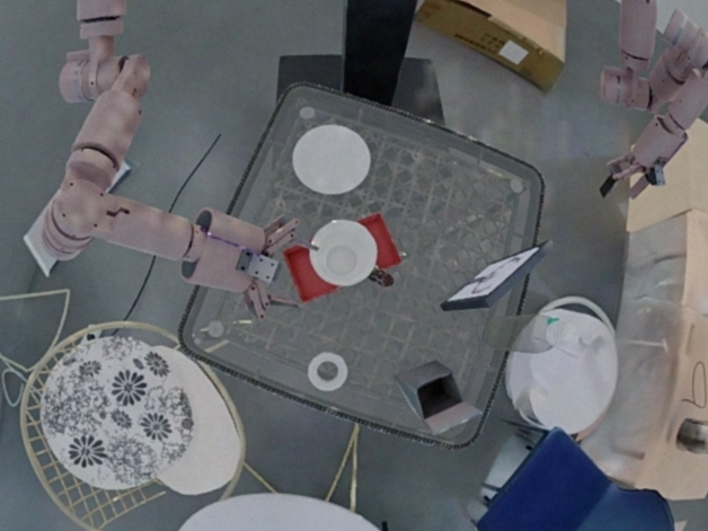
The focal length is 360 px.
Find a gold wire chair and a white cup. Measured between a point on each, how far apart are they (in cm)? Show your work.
Gold wire chair: pixel (24, 400), depth ≈ 58.1 cm
White cup: pixel (347, 245), depth ≈ 65.5 cm
Offset in the image plane ≈ 78.3 cm
Depth offset = 65.5 − 58.1 = 7.4 cm
Straight-line distance = √(offset in the image plane² + depth offset²) = √(78.3² + 7.4²) = 78.6 cm
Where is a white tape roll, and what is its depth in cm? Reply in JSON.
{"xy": [342, 364], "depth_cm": 60.3}
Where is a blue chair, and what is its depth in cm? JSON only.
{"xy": [552, 496], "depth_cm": 67.1}
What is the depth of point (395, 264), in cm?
64.1
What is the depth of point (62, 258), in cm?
34.8
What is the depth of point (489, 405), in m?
0.58
